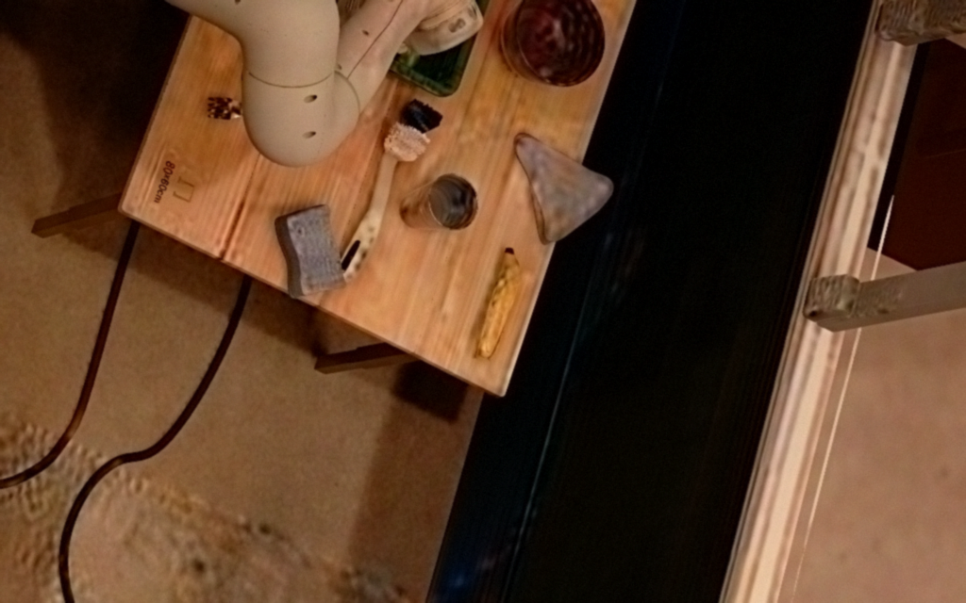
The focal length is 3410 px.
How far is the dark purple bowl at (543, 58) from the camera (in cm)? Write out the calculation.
True size ≈ 14.1 cm
Edges: (501, 43), (604, 43)
Apparent size = 604 - 501 = 103 px
Distance from the camera = focal length * true size / apparent size = 3410 * 14.1 / 103 = 466.8 cm
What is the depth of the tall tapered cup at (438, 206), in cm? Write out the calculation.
True size ≈ 6.9 cm
Edges: (438, 178), (438, 229)
Apparent size = 229 - 178 = 51 px
Distance from the camera = focal length * true size / apparent size = 3410 * 6.9 / 51 = 461.4 cm
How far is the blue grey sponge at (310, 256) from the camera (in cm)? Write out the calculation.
True size ≈ 10.8 cm
Edges: (300, 209), (318, 292)
Apparent size = sqrt((318 - 300)^2 + (292 - 209)^2) = 85 px
Distance from the camera = focal length * true size / apparent size = 3410 * 10.8 / 85 = 433.3 cm
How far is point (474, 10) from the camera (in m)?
4.033
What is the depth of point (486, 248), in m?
4.531
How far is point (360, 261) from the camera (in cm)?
440.4
